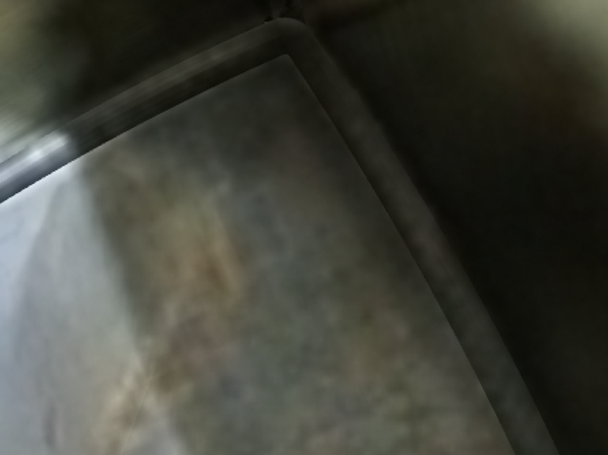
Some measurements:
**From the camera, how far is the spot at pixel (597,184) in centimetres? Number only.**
6.9

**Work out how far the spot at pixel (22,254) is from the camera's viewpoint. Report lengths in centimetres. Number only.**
16.9

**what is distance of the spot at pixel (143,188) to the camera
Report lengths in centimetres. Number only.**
17.1

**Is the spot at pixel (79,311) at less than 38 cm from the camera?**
yes

